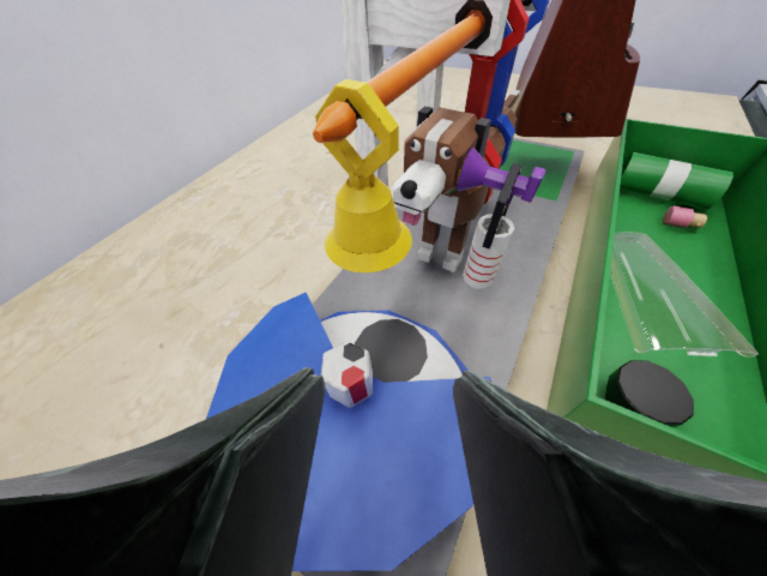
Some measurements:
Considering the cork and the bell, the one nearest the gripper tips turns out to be the bell.
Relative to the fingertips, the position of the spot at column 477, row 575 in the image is lower.
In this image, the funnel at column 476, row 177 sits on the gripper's right.
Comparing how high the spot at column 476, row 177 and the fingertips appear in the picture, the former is higher.
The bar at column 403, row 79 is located 10 cm from the end effector's fingertips.
